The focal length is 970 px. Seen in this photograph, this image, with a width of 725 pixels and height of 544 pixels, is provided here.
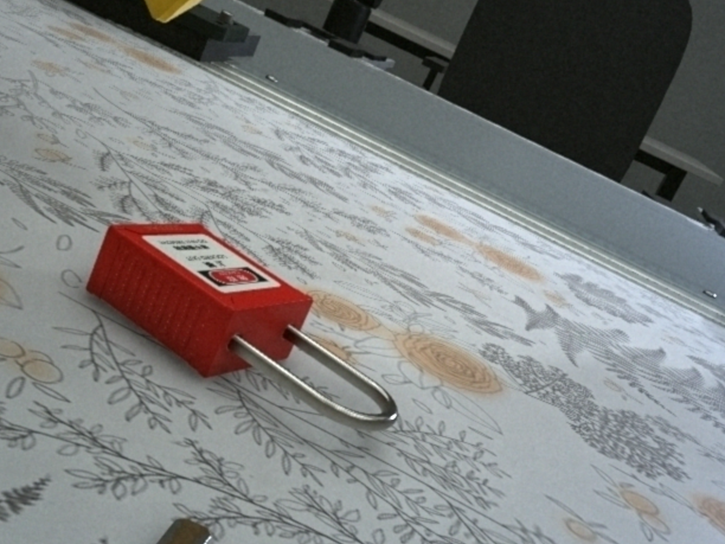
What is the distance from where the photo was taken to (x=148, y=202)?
352 mm

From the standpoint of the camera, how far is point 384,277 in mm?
391

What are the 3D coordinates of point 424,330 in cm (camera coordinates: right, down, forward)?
(2.3, 2.1, 35.2)

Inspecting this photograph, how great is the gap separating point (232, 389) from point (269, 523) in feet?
0.177

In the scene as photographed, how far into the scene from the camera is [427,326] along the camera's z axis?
357mm

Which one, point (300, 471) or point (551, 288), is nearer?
point (300, 471)

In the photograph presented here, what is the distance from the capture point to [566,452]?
301 mm

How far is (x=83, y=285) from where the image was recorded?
0.864 ft

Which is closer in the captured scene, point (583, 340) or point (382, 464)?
point (382, 464)

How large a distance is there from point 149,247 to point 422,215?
29.5 cm

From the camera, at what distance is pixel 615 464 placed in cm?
31.0

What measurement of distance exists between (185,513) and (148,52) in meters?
0.494

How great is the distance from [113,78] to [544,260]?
26.1cm

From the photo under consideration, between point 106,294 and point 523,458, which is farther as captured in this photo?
point 523,458

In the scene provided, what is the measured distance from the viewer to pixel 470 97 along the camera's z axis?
2.120m

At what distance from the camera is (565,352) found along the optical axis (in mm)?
404

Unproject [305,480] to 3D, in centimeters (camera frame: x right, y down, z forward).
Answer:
(-1.3, 4.7, 21.8)
